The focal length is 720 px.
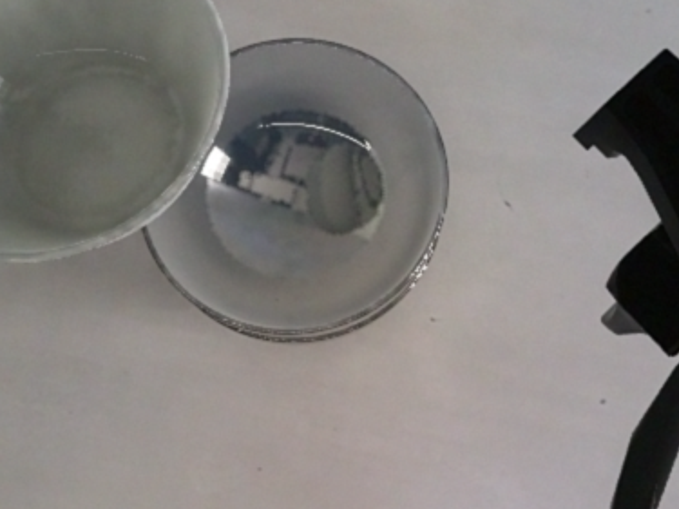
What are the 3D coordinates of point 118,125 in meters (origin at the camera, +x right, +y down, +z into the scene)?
(-0.092, -0.054, 0.300)

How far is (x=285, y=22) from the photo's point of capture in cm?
44.9

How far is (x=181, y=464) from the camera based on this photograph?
1.247 ft

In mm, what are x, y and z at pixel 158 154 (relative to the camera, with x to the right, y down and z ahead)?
(-74, -41, 295)

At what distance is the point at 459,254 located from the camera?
40.6 cm

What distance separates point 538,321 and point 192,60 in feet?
0.757

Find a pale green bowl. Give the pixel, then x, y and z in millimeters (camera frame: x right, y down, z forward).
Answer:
(49, 76), at (-123, -75, 307)

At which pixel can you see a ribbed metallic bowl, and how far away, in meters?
[290,243], 0.377 meters

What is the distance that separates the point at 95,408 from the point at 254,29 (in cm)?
24.4

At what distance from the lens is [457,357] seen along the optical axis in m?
0.391

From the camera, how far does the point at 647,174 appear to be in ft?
0.491

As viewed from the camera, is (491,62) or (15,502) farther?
(491,62)

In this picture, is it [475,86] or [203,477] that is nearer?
[203,477]

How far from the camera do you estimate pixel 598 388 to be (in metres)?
0.384

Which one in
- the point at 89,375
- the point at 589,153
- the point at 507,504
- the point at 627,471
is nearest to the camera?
the point at 627,471

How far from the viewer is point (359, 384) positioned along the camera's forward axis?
0.388 m

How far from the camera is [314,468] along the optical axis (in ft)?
1.239

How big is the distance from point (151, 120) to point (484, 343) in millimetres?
211

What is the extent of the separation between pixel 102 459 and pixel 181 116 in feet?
0.643
